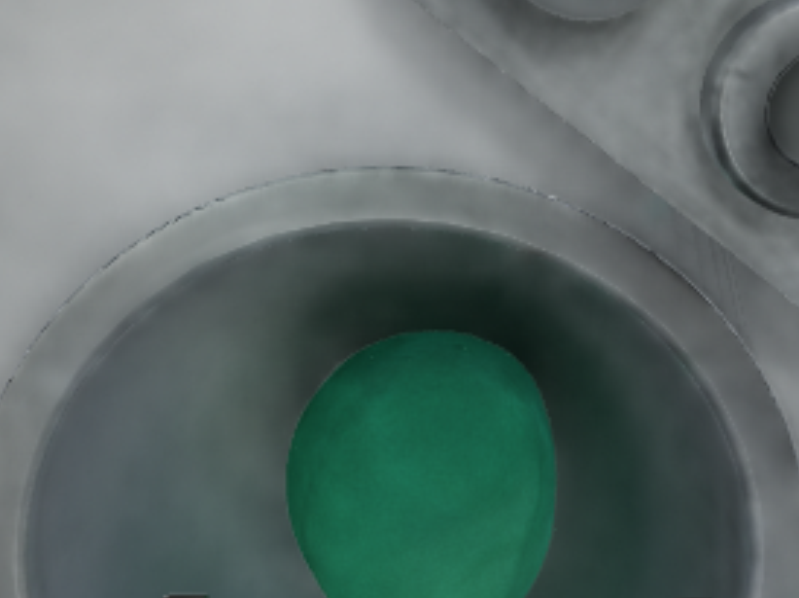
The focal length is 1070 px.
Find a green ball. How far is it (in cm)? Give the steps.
Location: (450, 544)
Endpoints: (285, 488), (556, 488)
Apparent span = 556 - 285 = 271 px
Real span ~ 5.8 cm
Distance = focal length * real span / apparent span = 1070 * 5.8 / 271 = 22.9 cm
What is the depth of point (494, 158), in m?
0.197
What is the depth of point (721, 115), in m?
0.174
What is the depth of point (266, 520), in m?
0.271
